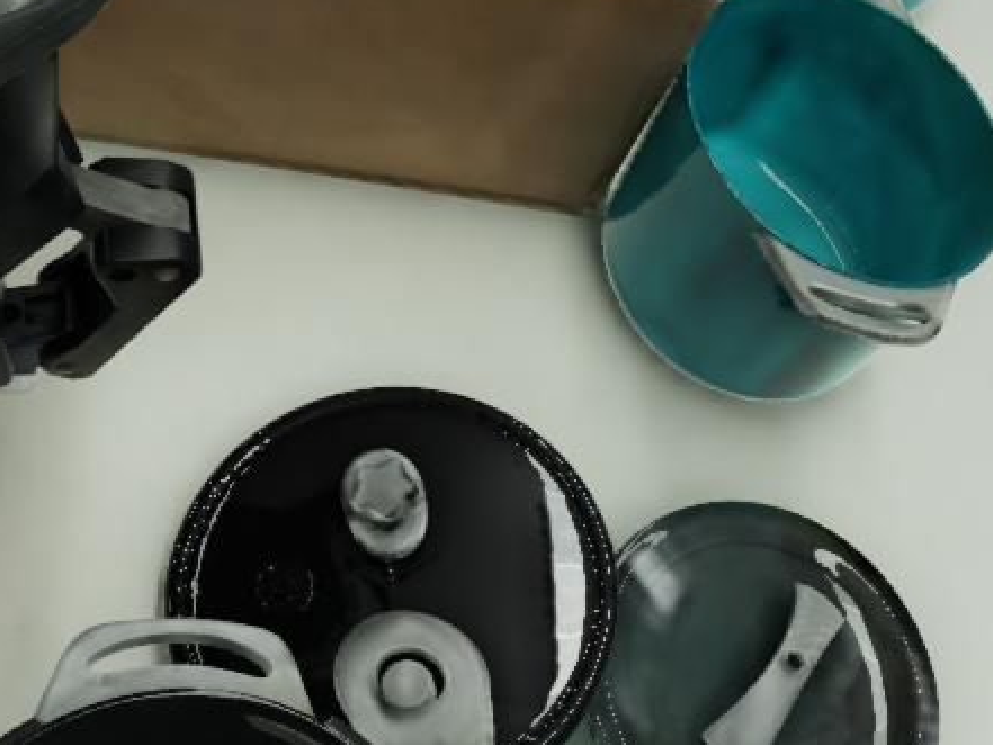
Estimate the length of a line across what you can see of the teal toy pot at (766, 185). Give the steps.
Physical size: about 13.4 cm
Edge pixels: (700, 382), (916, 29)
Size in pixels = sqrt((916 - 700)^2 + (382 - 29)^2) = 414 px
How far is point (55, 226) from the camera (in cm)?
28.1
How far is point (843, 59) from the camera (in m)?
0.465
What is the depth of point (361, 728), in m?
0.350
